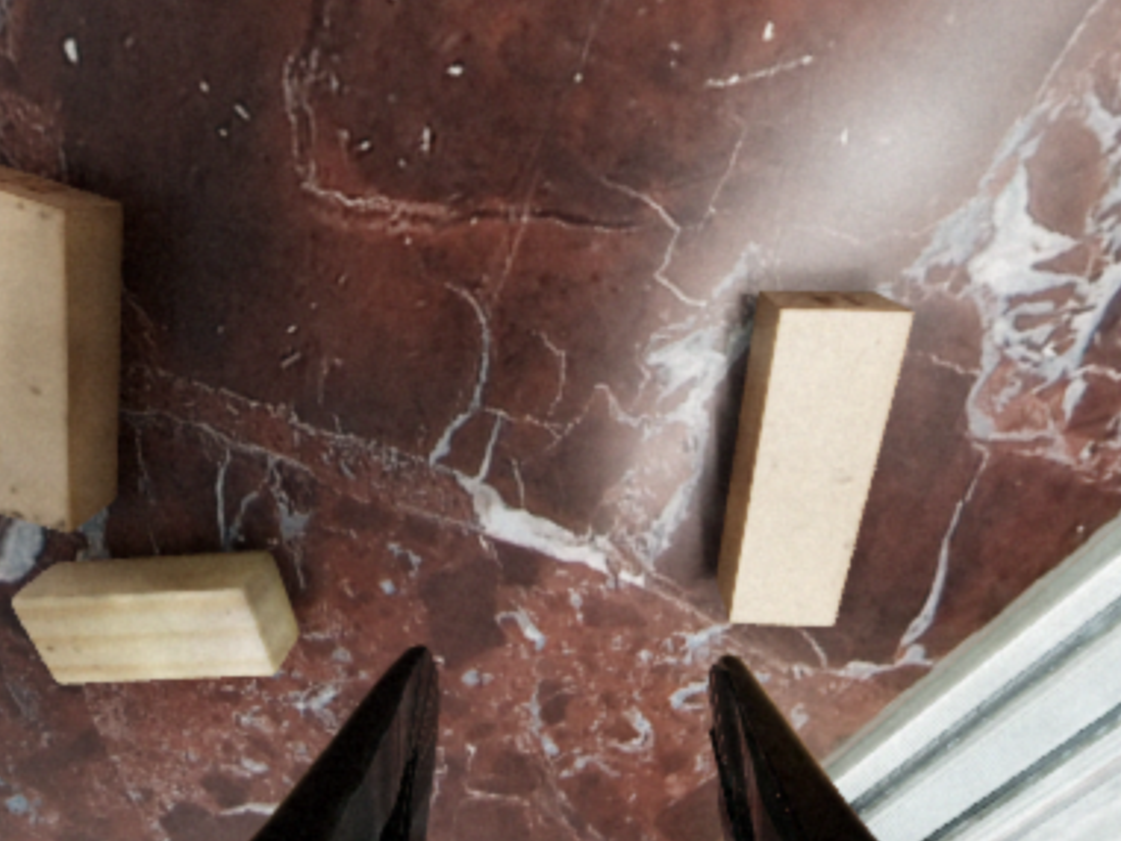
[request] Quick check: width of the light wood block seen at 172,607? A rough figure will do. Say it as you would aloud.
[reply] three centimetres
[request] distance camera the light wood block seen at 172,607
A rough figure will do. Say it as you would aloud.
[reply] fourteen centimetres
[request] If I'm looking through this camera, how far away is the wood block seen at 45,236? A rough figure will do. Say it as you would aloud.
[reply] eleven centimetres
